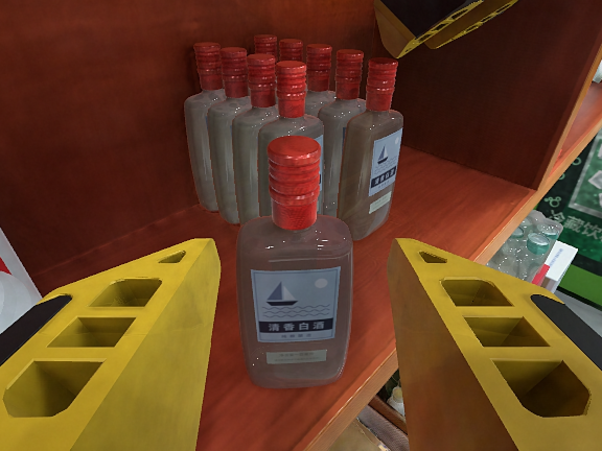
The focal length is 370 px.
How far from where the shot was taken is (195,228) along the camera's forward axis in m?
0.370

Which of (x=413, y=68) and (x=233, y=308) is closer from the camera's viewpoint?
(x=233, y=308)

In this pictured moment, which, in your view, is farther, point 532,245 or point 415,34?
point 532,245

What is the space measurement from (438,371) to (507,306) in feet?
0.061

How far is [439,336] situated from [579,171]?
5.785 feet

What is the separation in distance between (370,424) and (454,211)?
0.912m

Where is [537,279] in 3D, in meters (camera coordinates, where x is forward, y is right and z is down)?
(1.066, 0.703, 0.159)

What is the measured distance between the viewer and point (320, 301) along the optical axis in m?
0.182

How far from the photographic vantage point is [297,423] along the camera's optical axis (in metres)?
0.215

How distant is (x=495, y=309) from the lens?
6.7cm

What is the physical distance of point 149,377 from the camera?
65 mm

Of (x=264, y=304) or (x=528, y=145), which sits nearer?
(x=264, y=304)

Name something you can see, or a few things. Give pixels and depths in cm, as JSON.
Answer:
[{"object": "red capped glass bottle", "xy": [371, 160], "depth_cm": 30.1}]

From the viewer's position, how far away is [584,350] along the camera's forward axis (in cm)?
5.8

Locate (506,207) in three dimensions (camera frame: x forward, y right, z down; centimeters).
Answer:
(40.3, 23.0, -2.0)

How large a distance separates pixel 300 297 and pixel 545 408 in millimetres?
126

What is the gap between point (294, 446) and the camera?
0.205 metres

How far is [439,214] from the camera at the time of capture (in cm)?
39.1
